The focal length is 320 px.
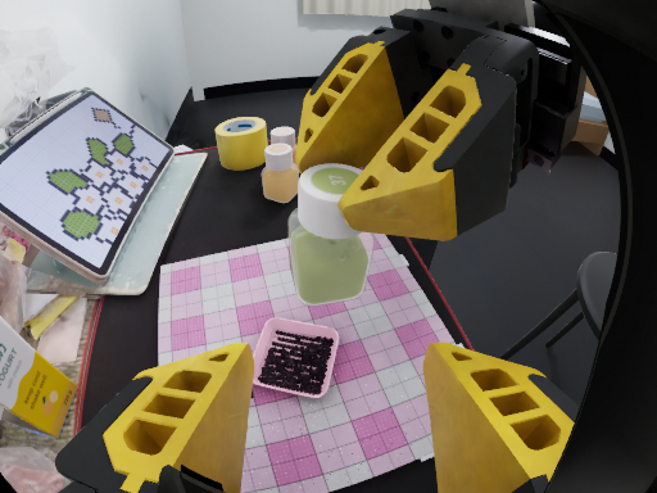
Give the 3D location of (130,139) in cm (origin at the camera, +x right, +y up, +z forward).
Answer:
(-25.9, 14.0, 34.8)

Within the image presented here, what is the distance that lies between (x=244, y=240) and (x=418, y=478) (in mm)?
245

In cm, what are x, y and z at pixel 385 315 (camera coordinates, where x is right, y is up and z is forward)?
(4.3, -5.2, 23.5)

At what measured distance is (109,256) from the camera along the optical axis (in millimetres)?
247

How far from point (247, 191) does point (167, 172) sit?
0.432 ft

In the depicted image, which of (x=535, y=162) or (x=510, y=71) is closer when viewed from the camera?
(x=510, y=71)

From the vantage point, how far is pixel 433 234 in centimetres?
10.8

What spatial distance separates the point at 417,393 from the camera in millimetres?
189

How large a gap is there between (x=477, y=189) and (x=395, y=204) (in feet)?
0.097

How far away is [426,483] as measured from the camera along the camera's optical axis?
0.147 m

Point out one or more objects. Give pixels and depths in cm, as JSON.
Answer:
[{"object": "pink paper scrap", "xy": [63, 338], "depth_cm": 20.6}, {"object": "tablet", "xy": [94, 163], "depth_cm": 28.1}, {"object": "pink square bead tray", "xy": [273, 328], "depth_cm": 22.0}, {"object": "small jar", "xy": [312, 257], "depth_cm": 12.1}, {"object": "yellow tape roll", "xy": [250, 144], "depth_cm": 37.2}]

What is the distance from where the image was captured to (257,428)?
0.560ft

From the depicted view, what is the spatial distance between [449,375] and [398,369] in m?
0.131

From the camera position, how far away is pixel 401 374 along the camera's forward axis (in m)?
0.199

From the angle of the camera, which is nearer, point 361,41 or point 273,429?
point 361,41

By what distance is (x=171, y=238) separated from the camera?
29.9cm

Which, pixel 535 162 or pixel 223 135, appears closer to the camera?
pixel 535 162

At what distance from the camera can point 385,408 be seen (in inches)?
7.16
